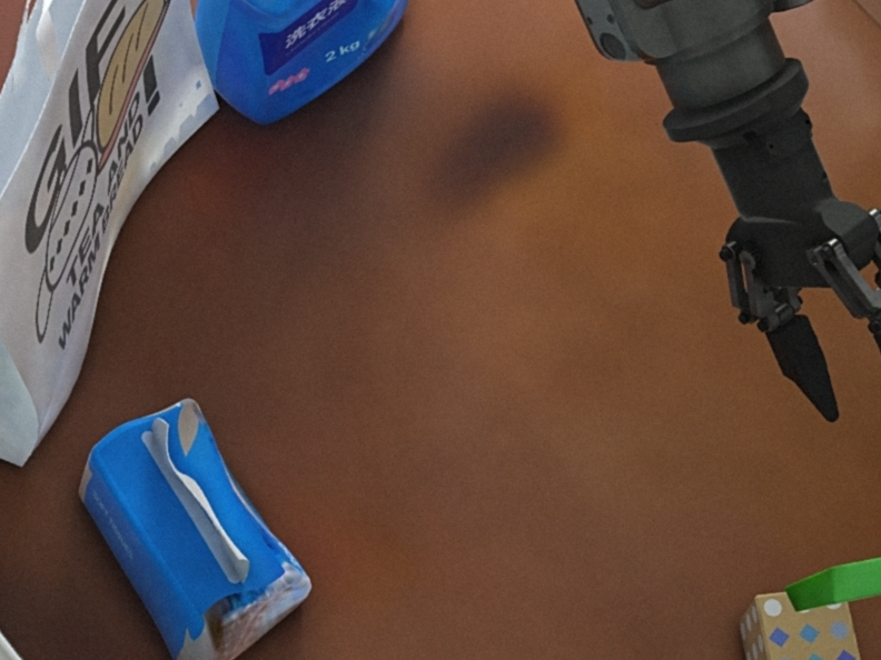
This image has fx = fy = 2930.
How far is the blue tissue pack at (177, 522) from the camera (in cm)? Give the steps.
Actual size: about 14.9 cm
Edges: (116, 427), (254, 642)
Size in pixels = sqrt((254 - 116)^2 + (642 - 427)^2) = 255 px
Distance = focal length * actual size / size in pixels = 2930 * 14.9 / 255 = 171.2 cm
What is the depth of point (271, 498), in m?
1.762
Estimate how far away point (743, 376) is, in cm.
180.0
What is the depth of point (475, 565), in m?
1.747
